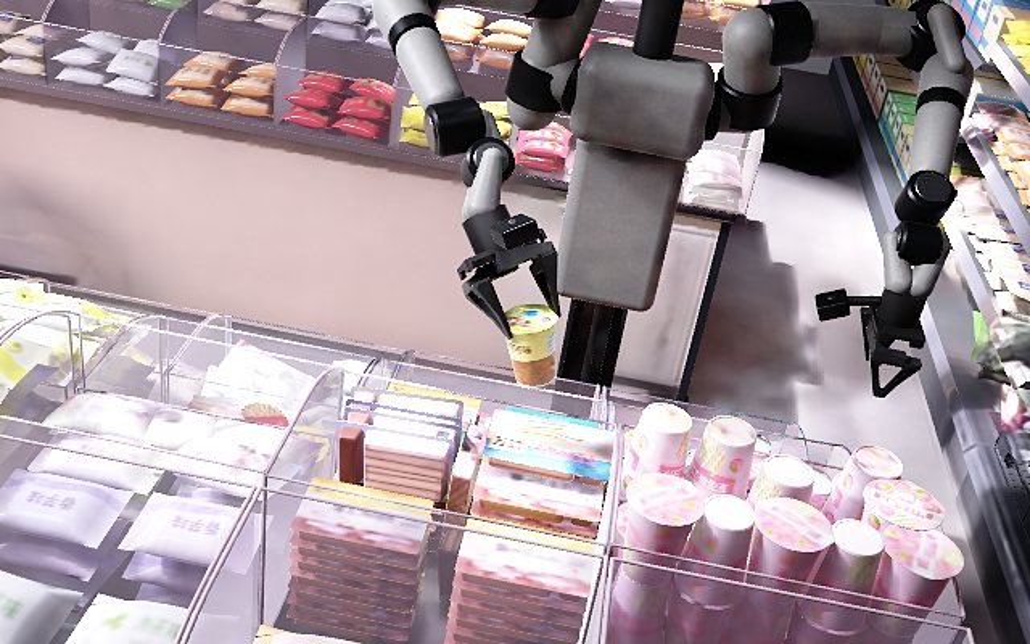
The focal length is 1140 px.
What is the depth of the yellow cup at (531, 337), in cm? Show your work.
Physical size ≈ 9.9 cm
Edges: (531, 304), (531, 388)
Apparent size = 388 − 304 = 84 px
Depth = focal length × physical size ÷ apparent size = 1140 × 9.9 ÷ 84 = 134.4 cm
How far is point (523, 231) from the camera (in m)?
1.232
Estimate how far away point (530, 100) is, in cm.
168.8
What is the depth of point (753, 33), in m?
1.559
